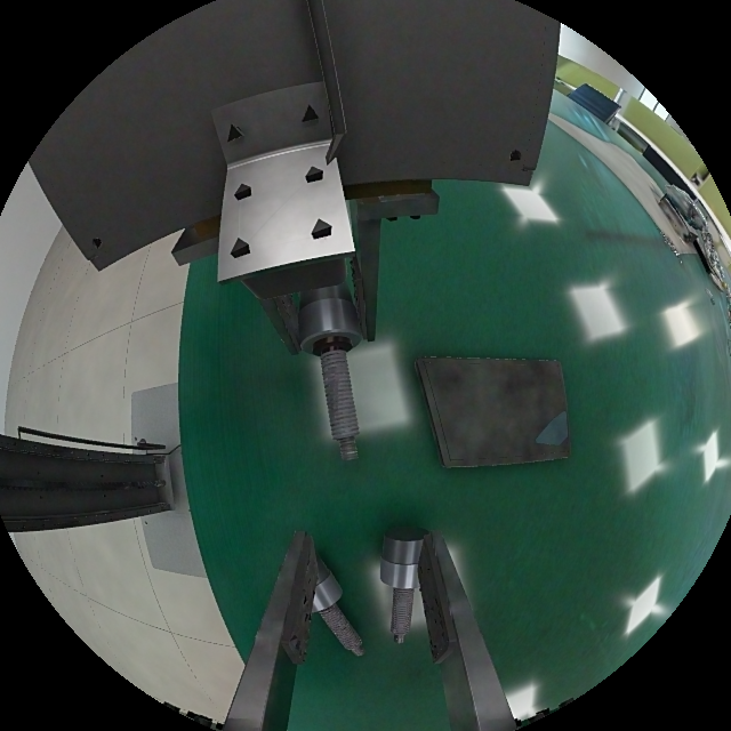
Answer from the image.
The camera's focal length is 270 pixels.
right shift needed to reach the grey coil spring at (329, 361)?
no
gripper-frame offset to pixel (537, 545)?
right: 134 millimetres, down: 82 millimetres, forward: 49 millimetres
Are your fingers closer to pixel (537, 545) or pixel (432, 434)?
pixel (432, 434)
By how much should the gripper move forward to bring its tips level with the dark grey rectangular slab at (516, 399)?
99 millimetres
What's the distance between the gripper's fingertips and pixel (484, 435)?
119 millimetres
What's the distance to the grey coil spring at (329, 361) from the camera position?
130 millimetres
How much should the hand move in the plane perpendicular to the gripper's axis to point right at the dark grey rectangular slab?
right: 109 millimetres, up: 27 millimetres
